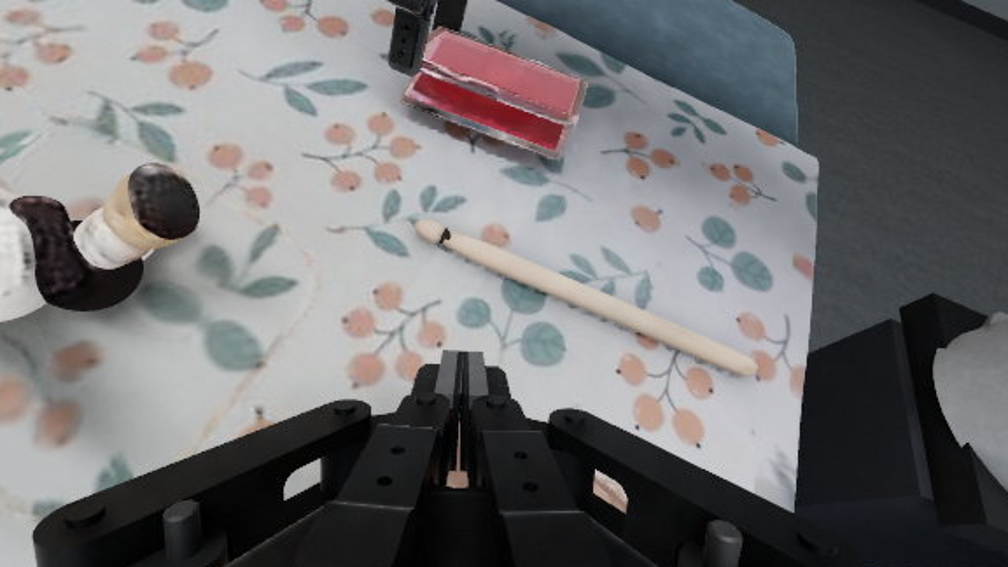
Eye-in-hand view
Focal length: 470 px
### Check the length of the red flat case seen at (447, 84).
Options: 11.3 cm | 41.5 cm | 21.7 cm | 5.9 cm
11.3 cm

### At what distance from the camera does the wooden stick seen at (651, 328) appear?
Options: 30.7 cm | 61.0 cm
30.7 cm

